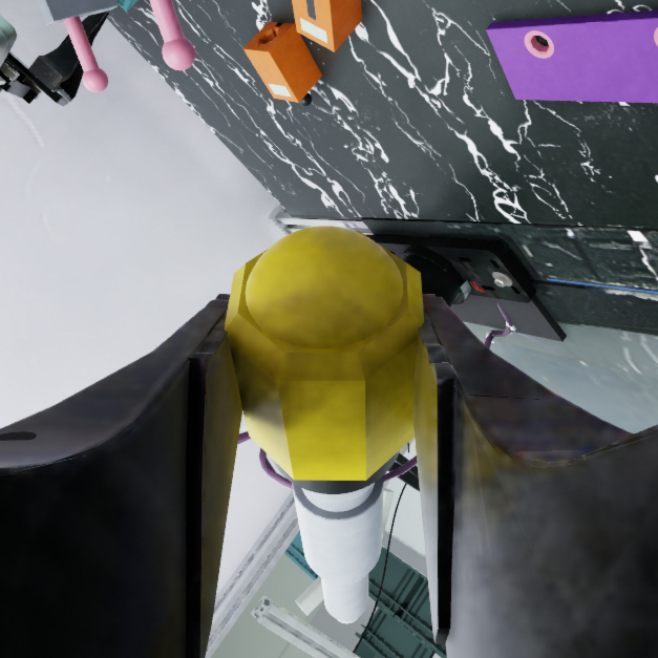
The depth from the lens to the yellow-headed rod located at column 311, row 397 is twelve centimetres.
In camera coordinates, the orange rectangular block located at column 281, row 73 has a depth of forty-nine centimetres.
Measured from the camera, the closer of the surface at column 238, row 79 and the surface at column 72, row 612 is the surface at column 72, row 612.
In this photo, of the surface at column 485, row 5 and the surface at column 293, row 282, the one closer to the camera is the surface at column 293, row 282.
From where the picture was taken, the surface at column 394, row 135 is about fifty-three centimetres away.
